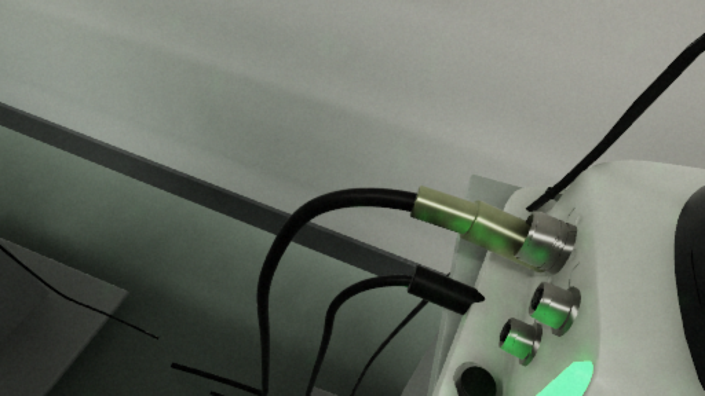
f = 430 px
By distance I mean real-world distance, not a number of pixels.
**Question:** Please compute the straight-line distance between the spot at pixel 404,382 and the spot at pixel 254,344. No need to be exact. Say it as you would aloud.
**Answer:** twelve inches

**Question:** Estimate the camera's range to the spot at pixel 90,246. No need to be exact. Say it as you would aloud.
**Answer:** thirty-seven inches

**Question:** please estimate depth for the spot at pixel 273,294
No need to be exact. Say it as you would aloud.
**Answer:** thirty-six inches

**Question:** Need to know how much deeper the spot at pixel 404,382 is than the spot at pixel 580,209. No need to be exact. Say it as you would aloud.
**Answer:** twenty-five inches

**Question:** Tell me how far into the scene the spot at pixel 146,303 sits, measured from the camera. No need to be exact. Say it as you would aloud.
**Answer:** thirty-four inches

**Question:** In this photo, does the spot at pixel 254,344 lie less than 60 inches from the point the shot was taken from? Reply YES or NO.
**Answer:** YES

